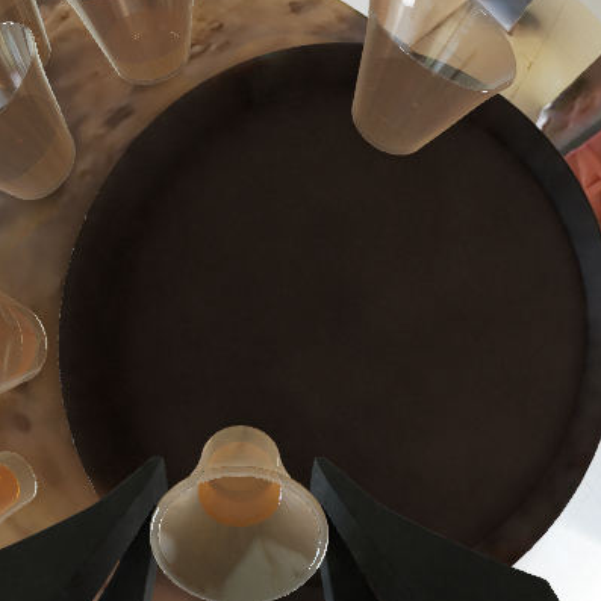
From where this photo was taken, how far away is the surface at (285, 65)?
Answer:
approx. 18.1 cm
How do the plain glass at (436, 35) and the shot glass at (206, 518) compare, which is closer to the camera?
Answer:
the shot glass
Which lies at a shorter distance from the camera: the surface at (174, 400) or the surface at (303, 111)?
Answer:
the surface at (174, 400)
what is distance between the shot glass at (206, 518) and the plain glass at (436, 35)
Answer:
approx. 25.0 cm
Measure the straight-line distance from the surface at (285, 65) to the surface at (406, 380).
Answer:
approx. 18.9 cm
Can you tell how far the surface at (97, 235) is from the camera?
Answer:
approx. 15.2 cm
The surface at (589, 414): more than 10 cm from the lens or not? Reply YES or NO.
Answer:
YES
